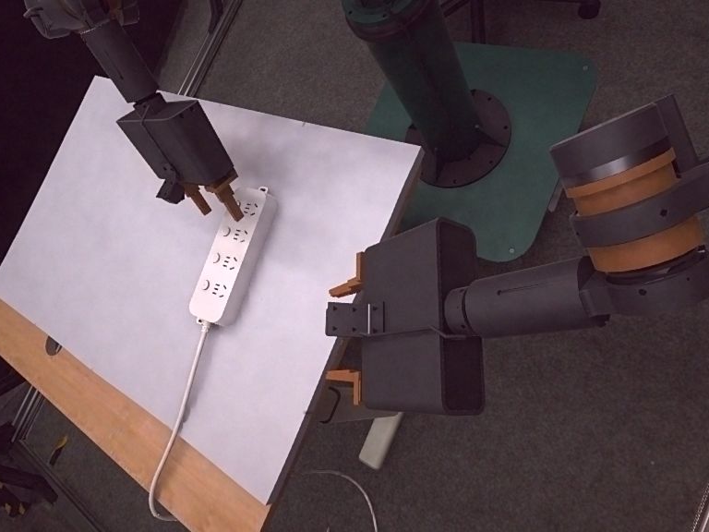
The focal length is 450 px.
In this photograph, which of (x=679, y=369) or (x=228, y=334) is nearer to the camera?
(x=228, y=334)

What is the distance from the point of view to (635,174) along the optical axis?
0.653 ft

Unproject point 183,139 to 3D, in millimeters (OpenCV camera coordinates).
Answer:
(-193, -143, 520)

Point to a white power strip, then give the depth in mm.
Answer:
[233,243], 664 mm

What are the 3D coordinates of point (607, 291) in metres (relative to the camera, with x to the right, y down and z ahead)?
(0.134, 0.013, 0.230)

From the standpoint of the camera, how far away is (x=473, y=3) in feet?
4.19

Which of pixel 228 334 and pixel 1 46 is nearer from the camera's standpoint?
pixel 228 334

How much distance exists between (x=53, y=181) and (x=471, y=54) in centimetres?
98.0

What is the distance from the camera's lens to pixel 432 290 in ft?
1.05

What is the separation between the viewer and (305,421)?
580mm

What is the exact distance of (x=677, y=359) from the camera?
0.95 m

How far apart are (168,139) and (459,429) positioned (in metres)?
0.94

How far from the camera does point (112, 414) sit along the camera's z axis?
74.9 cm

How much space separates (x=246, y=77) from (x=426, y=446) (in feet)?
4.96

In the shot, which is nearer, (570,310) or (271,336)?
(570,310)

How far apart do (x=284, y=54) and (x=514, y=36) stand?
865 mm

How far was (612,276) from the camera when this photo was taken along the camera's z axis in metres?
0.23

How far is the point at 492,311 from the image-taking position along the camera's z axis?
28.3cm
